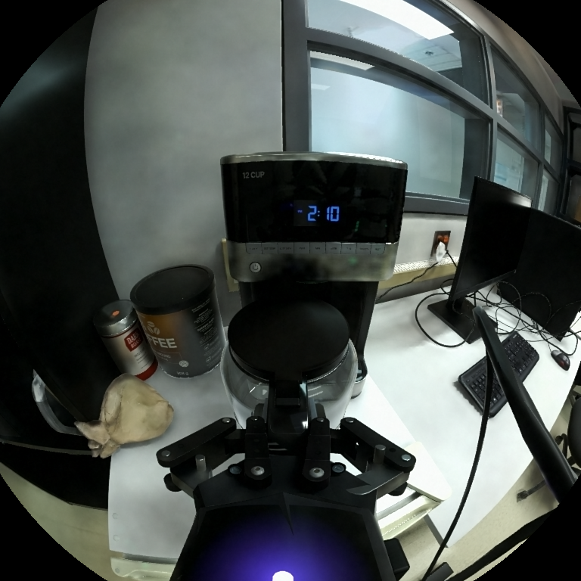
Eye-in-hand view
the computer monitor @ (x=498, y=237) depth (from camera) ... 0.523 m.
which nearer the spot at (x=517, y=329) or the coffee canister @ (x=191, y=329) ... The coffee canister @ (x=191, y=329).
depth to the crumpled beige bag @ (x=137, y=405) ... 0.280 m.
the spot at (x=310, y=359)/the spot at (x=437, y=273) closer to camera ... The spot at (x=310, y=359).
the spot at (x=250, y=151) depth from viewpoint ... 0.426 m.
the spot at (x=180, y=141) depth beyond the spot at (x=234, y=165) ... 0.175 m.
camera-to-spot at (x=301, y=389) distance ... 0.163 m.
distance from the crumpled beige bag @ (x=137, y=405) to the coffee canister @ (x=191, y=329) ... 0.156 m.
